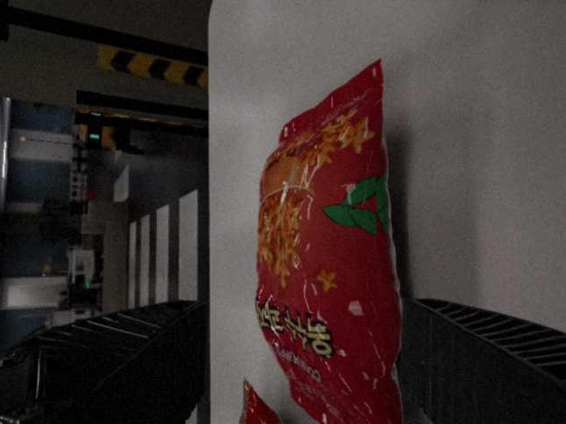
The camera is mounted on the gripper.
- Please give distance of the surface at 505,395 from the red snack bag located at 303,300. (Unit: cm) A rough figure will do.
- ~18 centimetres
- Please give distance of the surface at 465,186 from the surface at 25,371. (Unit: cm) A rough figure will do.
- ~22 centimetres
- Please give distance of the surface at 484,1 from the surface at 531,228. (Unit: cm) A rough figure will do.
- ~12 centimetres
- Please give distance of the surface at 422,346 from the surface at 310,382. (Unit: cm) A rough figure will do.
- ~19 centimetres
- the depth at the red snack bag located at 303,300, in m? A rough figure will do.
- ~0.25 metres
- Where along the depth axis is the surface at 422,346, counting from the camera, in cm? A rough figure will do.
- ~10 centimetres
